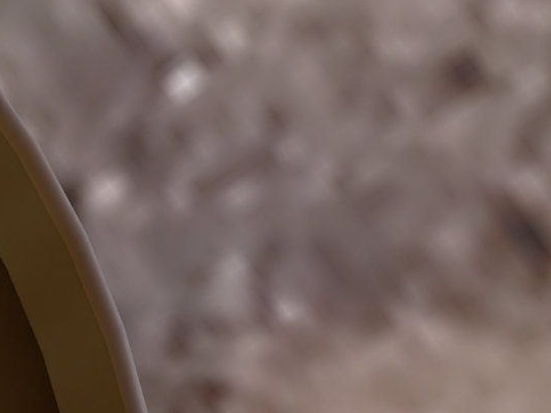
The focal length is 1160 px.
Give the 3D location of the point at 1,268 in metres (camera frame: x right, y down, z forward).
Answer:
(-0.032, 0.007, 0.135)

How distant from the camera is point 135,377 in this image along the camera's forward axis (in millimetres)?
122

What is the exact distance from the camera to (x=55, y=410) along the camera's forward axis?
139 millimetres

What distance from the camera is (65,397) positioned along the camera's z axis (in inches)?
4.79

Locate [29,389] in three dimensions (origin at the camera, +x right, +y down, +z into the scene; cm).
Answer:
(-3.0, 2.2, 13.9)

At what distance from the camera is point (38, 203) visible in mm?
115

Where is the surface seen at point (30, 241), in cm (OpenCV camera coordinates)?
(-2.5, 0.4, 11.7)

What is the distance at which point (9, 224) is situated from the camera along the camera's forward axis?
0.12 metres

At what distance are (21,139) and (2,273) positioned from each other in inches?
0.98

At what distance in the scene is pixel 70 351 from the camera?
0.392 feet

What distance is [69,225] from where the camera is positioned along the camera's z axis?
0.12 metres

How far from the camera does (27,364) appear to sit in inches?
5.44

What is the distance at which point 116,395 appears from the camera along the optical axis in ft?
0.39
